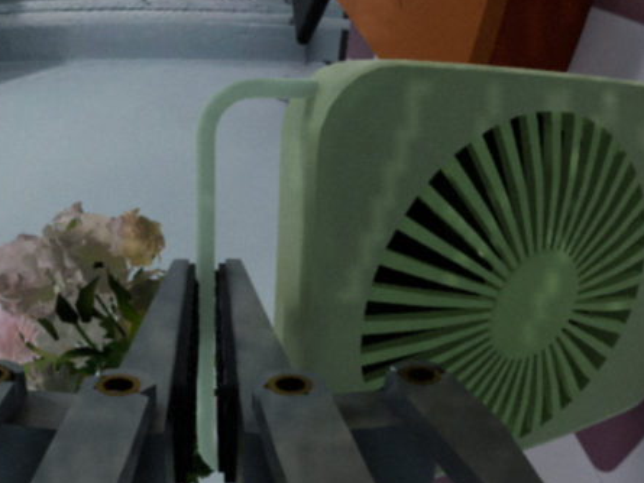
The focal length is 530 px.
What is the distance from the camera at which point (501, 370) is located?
0.516 feet

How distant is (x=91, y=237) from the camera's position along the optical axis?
30.8cm

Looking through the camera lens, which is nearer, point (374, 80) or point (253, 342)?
point (253, 342)

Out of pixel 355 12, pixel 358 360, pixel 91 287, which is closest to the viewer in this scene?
pixel 358 360

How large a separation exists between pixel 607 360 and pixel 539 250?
0.072 meters

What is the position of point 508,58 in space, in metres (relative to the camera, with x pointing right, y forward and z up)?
(0.101, 0.256, 0.091)

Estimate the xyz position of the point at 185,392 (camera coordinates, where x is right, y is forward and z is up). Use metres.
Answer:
(-0.020, 0.079, -0.024)

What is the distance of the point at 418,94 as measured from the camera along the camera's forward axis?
0.123 m

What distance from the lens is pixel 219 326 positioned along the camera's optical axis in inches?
4.18

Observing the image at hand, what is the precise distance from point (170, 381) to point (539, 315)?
0.390 ft

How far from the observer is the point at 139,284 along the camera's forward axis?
34.3 centimetres

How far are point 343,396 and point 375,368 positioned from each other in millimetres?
87

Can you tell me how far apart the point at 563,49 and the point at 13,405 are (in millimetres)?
293

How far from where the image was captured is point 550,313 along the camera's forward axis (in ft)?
0.512

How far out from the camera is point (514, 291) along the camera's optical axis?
5.81 inches

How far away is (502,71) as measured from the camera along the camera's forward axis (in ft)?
0.429
